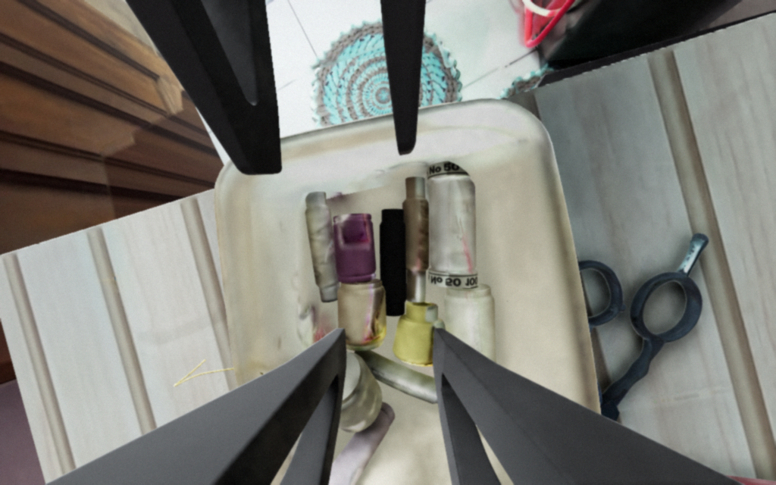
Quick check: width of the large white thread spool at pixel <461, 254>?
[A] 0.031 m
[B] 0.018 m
[B]
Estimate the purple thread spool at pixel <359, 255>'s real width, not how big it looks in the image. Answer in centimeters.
1.7 cm.
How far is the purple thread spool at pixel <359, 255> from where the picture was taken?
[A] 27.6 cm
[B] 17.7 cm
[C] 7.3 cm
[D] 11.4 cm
[D]
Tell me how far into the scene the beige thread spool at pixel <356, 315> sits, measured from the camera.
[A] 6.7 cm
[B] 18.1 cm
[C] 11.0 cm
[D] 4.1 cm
[C]
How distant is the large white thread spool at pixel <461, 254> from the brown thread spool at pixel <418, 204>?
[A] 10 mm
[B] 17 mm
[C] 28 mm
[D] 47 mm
[C]
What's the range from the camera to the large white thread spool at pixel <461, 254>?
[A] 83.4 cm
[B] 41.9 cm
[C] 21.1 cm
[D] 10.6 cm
[D]
